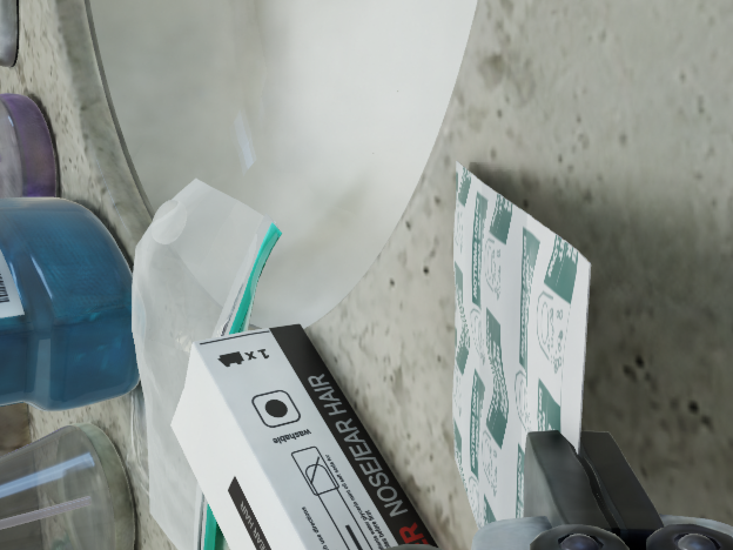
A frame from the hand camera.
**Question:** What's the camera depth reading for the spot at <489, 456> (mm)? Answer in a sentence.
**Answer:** The photo places the spot at <489, 456> at a depth of 225 mm.

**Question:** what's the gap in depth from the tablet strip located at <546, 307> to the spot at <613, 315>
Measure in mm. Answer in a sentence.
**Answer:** From the viewpoint, the spot at <613, 315> is farther than the tablet strip located at <546, 307> by approximately 75 mm.

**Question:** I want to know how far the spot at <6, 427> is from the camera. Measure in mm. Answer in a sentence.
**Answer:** Along the camera's viewing axis, the spot at <6, 427> is 636 mm out.

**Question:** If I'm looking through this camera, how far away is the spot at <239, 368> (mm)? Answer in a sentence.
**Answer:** Measured from the camera, the spot at <239, 368> is 336 mm away.

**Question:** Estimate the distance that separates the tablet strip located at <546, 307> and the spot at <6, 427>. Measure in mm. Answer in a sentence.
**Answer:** In the real scene, the tablet strip located at <546, 307> and the spot at <6, 427> are separated by 538 mm, point to point.

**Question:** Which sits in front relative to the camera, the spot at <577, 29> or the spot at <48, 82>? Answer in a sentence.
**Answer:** Weighing the spot at <577, 29> against the spot at <48, 82> for camera distance, the nearer is the spot at <577, 29>.

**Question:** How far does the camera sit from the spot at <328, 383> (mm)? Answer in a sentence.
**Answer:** Relative to the camera, the spot at <328, 383> sits at a depth of 345 mm.

